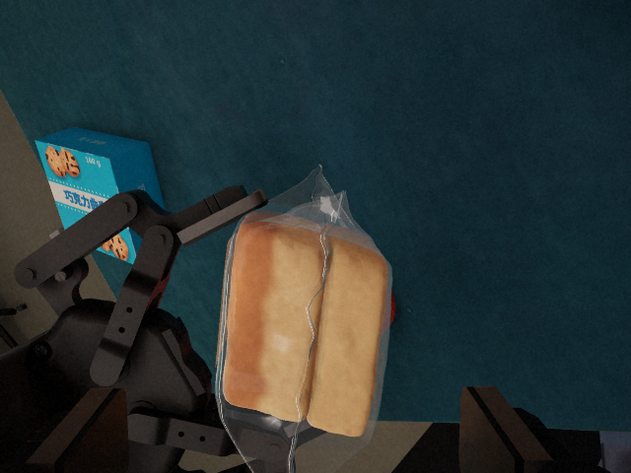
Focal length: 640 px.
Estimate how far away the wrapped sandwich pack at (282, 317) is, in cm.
21.3
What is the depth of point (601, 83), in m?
0.40
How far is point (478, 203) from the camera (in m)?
0.49
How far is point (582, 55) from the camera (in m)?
0.40
